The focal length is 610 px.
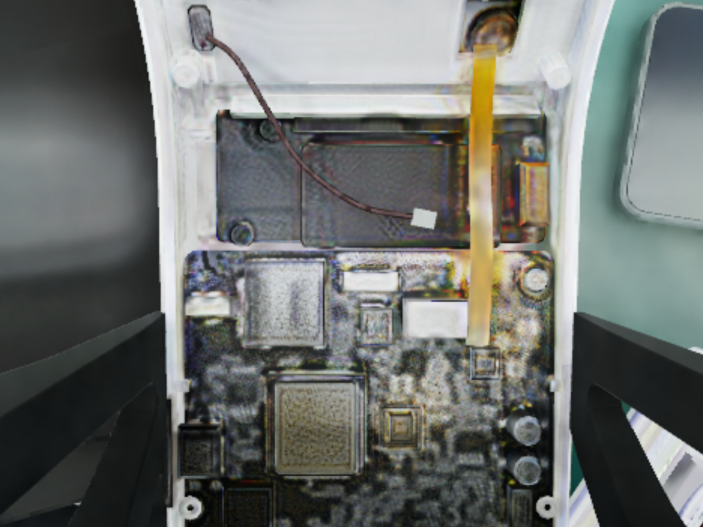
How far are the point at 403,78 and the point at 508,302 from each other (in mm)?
45

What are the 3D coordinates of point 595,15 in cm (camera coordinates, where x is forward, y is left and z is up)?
(10.0, -3.9, 4.0)

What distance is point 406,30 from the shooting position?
0.105 metres

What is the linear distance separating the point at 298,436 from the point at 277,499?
0.043ft

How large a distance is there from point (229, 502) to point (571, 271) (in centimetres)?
7.4

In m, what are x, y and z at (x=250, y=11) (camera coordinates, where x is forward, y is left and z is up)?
(0.102, 0.017, 0.042)

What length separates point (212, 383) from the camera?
11.0cm

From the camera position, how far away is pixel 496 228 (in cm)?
11.3

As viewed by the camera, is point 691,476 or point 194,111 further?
point 691,476

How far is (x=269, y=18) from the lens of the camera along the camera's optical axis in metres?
0.103

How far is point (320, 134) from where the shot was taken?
0.376ft

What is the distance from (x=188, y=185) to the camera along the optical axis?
0.116 metres

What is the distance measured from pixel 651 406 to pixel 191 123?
90 mm

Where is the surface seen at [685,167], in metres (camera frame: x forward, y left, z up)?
(0.207, -0.111, 0.032)

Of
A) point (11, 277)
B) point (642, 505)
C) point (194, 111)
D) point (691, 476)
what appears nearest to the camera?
point (642, 505)

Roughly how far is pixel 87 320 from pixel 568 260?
10.6 centimetres

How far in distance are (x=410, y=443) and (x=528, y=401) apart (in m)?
0.023

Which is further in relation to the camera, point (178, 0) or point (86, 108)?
point (86, 108)

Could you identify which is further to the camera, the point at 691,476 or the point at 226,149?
the point at 691,476

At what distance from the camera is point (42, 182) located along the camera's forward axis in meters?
0.143

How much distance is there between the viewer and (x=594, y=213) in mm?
217

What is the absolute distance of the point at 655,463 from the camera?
6.43 inches

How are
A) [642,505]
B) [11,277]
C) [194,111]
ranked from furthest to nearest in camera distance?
[11,277] → [194,111] → [642,505]
